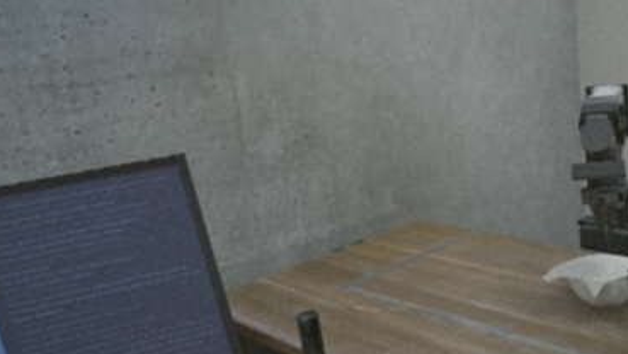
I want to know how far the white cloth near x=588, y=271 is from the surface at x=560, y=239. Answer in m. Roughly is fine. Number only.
1.3
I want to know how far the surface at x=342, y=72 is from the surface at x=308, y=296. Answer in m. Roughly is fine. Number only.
0.6
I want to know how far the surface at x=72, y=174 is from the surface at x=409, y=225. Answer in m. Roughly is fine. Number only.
1.2
